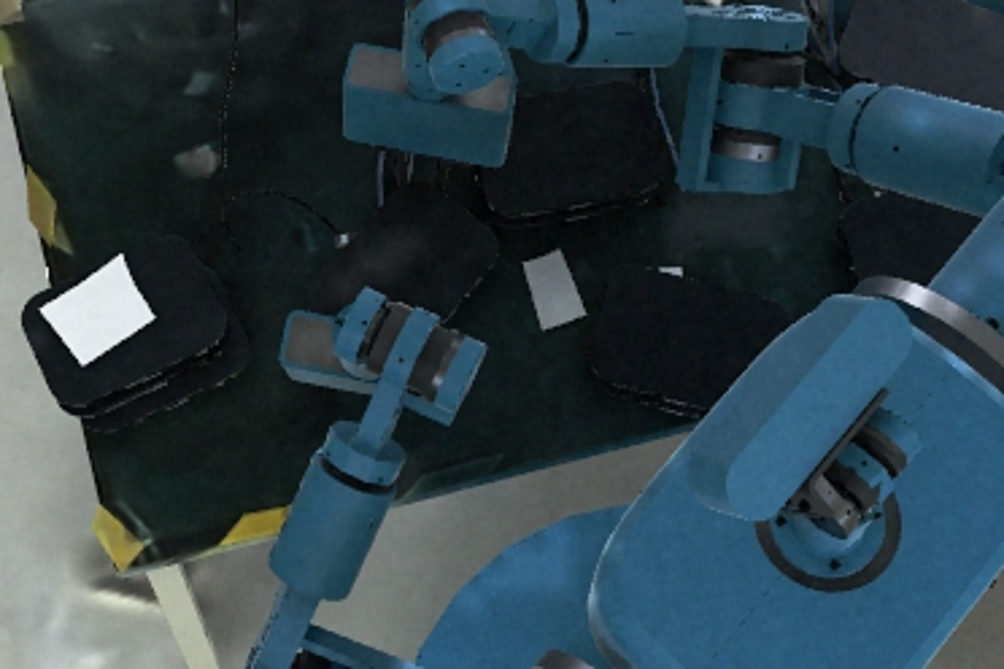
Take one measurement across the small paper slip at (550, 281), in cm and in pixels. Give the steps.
Actual size ≈ 6.6 cm
Edges: (542, 256), (564, 323)
Apparent size = sqrt((564 - 542)^2 + (323 - 256)^2) = 71 px
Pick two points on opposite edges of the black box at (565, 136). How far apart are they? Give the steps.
Actual size ≈ 11.1 cm
Edges: (557, 91), (579, 207)
Apparent size = sqrt((579 - 557)^2 + (207 - 91)^2) = 118 px
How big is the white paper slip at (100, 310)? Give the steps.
Actual size ≈ 7.5 cm
Edges: (62, 337), (134, 288)
Apparent size = sqrt((134 - 62)^2 + (337 - 288)^2) = 87 px
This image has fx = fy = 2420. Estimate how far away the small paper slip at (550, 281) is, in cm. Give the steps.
Distance = focal length * actual size / apparent size = 2420 * 6.6 / 71 = 225.0 cm
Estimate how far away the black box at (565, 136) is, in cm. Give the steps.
Distance = focal length * actual size / apparent size = 2420 * 11.1 / 118 = 227.6 cm
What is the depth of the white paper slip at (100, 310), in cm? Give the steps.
Distance = focal length * actual size / apparent size = 2420 * 7.5 / 87 = 208.6 cm
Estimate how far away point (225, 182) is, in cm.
222.5
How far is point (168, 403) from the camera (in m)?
2.116
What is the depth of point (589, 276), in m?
2.180
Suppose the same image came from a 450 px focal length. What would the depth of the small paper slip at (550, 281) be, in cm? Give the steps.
Distance = focal length * actual size / apparent size = 450 * 6.6 / 71 = 41.8 cm
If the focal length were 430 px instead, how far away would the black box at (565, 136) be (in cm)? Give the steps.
Distance = focal length * actual size / apparent size = 430 * 11.1 / 118 = 40.4 cm
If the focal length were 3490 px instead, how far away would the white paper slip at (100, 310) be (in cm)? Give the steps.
Distance = focal length * actual size / apparent size = 3490 * 7.5 / 87 = 300.9 cm
